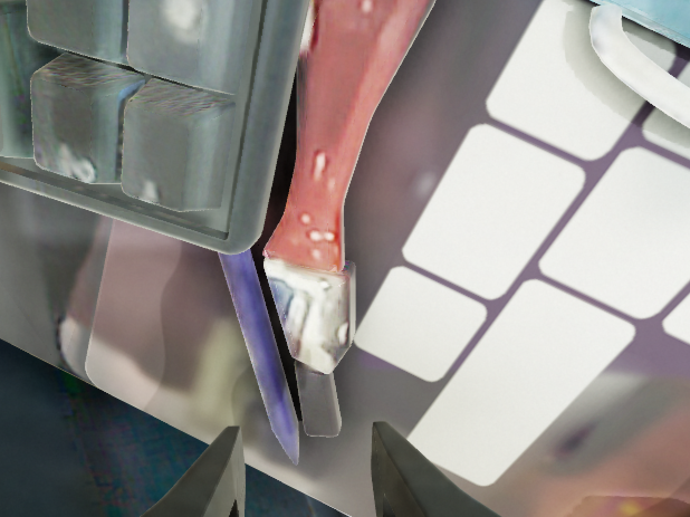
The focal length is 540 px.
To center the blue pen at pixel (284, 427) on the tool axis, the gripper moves 0.01 m left and 0.03 m down.
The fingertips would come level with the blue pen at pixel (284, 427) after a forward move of 0.04 m.
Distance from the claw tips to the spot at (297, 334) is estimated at 0.03 m.
